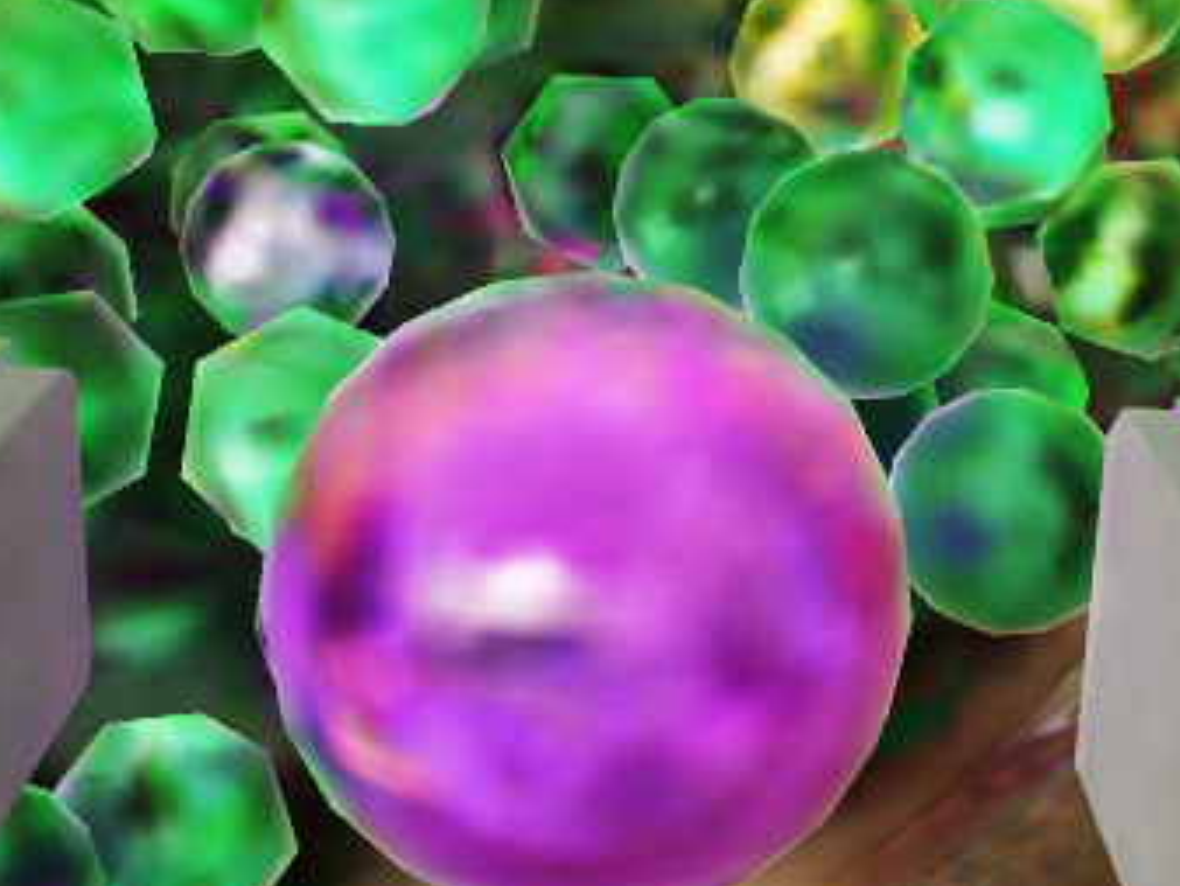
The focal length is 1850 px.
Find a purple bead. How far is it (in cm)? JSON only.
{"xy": [691, 677], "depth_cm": 7.2}
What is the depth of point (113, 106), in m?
0.106
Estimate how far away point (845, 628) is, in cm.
7.6
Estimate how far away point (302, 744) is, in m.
0.080
